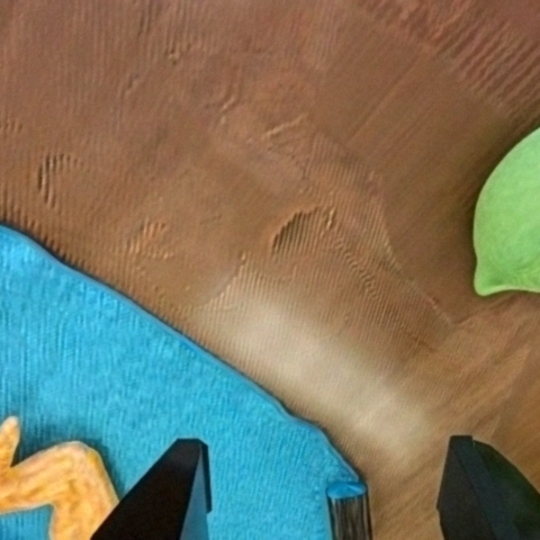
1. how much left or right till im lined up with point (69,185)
Something like 3.3 inches left.
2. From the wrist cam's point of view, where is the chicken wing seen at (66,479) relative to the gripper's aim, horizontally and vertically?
You'd go 3.7 inches left and 2.0 inches down.
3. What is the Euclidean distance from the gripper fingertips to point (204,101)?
About 4.4 inches straight-line.
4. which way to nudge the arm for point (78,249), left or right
It's left for point (78,249).
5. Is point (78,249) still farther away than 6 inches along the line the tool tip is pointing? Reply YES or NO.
NO
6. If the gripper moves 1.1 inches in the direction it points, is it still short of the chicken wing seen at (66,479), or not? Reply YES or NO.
YES
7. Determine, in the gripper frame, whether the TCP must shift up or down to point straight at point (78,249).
It's up in the gripper's frame.
